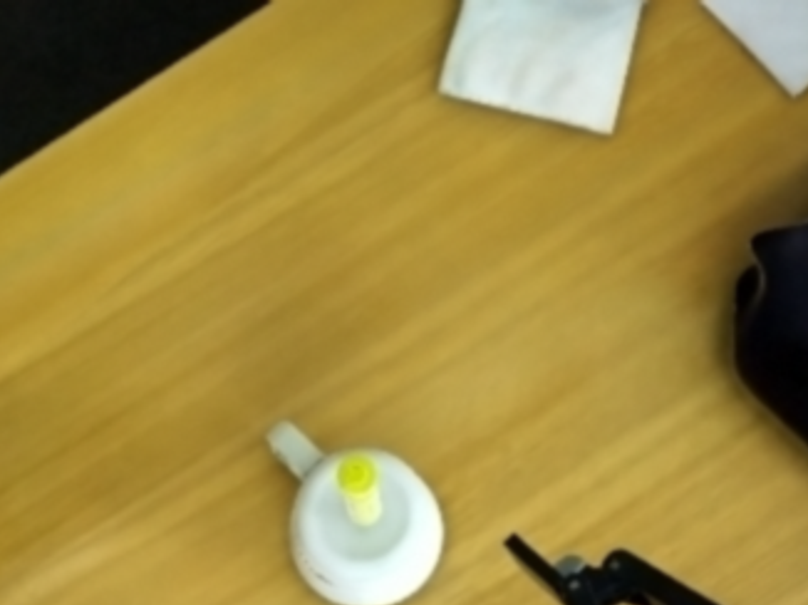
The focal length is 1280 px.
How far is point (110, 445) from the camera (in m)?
0.82
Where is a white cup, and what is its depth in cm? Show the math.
Location: (405, 564)
Endpoints: (290, 523), (431, 494)
Apparent size = sqrt((431 - 290)**2 + (523 - 494)**2) = 144 px
Actual size ~ 8.1 cm
Distance from the camera = focal length * actual size / apparent size = 1280 * 8.1 / 144 = 72.0 cm
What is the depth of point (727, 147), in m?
0.83
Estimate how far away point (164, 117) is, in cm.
85.3
